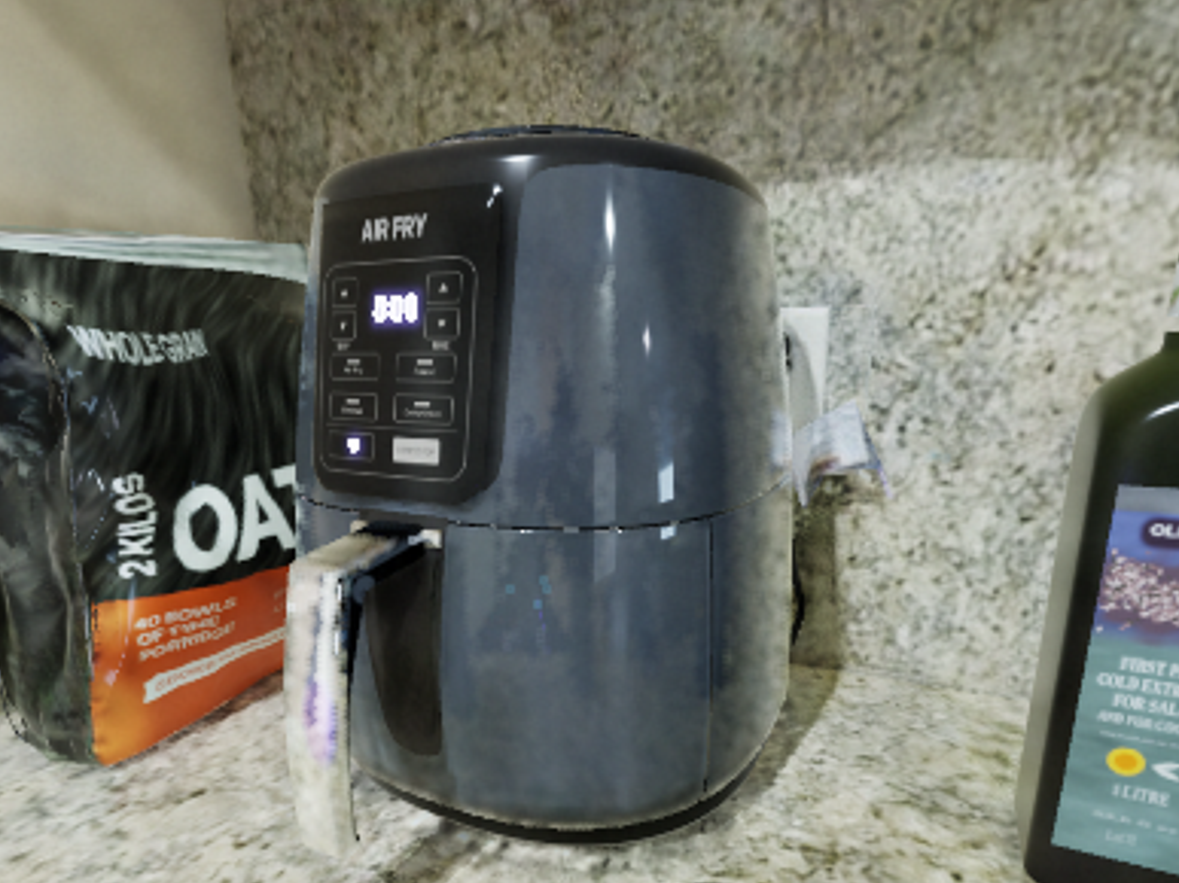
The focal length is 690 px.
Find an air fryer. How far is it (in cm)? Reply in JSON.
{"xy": [653, 284], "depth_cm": 27.6}
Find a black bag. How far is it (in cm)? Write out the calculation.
Position in the image: (120, 436)
Opposite edges: (83, 763), (108, 232)
Size in the image = √((108 − 83)² + (763 − 232)²) = 532 px
Real size ≈ 33.0 cm
Depth = focal length × real size ÷ size in the image = 690 × 33.0 ÷ 532 = 42.8 cm
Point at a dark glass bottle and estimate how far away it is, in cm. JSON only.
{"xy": [1150, 753], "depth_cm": 28.2}
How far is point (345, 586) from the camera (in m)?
0.25
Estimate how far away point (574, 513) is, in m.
0.28
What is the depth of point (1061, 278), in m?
0.41
